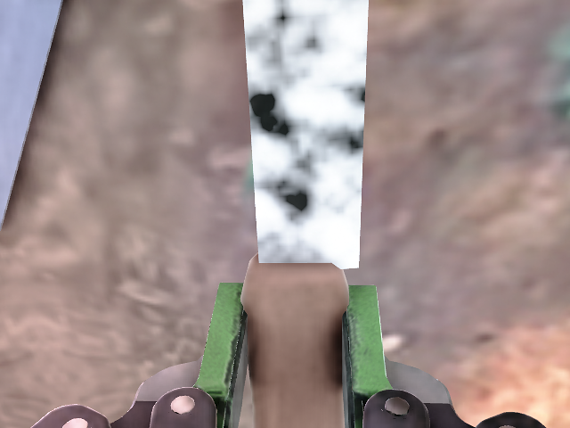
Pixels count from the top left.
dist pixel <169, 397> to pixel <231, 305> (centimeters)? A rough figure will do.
3 cm
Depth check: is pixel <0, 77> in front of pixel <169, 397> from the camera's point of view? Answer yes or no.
No
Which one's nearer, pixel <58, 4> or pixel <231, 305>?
Pixel <231, 305>
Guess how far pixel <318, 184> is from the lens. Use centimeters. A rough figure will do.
13 cm
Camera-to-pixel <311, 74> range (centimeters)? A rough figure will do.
12 cm
